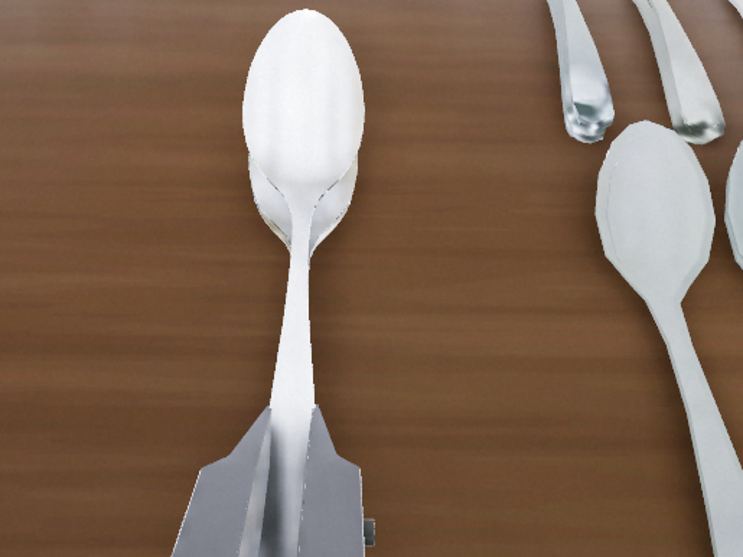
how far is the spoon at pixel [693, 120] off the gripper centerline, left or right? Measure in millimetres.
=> Right by 180 millimeters.
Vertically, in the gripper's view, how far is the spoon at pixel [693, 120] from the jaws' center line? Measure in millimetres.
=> Up by 68 millimeters.
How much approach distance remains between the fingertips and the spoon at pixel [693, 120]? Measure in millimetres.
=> Roughly 125 millimeters.
